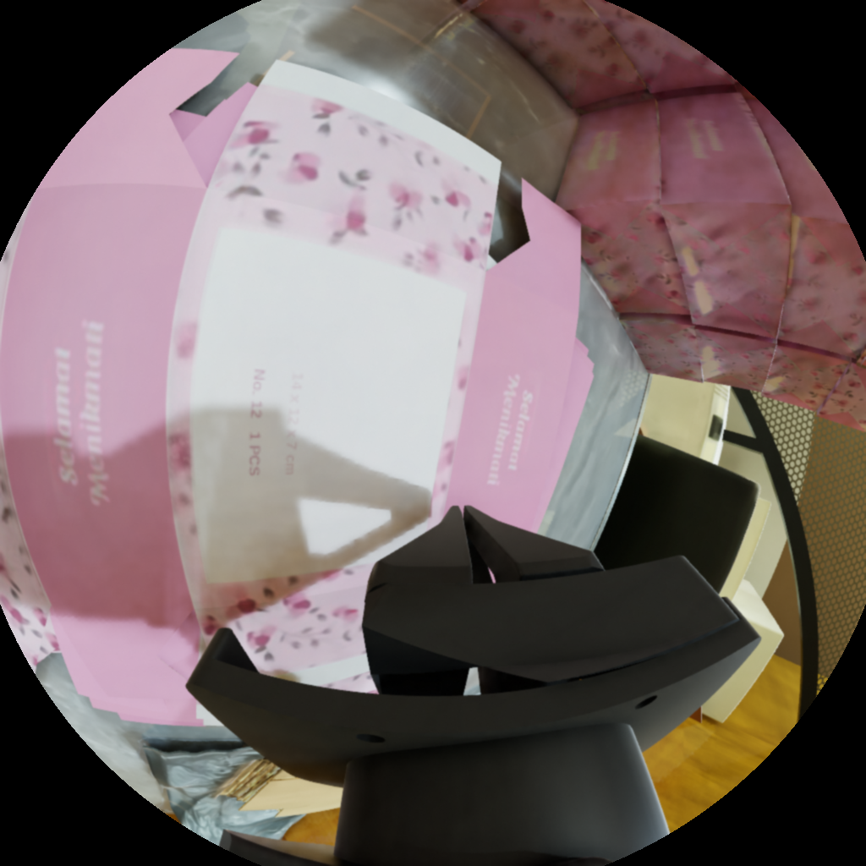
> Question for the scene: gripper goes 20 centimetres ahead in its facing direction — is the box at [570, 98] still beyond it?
Nope.
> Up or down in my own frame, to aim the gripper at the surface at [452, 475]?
up
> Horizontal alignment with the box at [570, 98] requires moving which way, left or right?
right
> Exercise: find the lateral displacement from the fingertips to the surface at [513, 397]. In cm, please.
right 2.7
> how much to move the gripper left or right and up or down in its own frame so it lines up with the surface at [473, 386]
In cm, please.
right 0.6 and up 5.3
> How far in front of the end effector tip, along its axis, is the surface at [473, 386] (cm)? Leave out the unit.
2.1
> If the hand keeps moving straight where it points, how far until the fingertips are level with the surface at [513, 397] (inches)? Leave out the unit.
1.3
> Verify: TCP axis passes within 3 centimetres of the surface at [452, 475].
Yep.
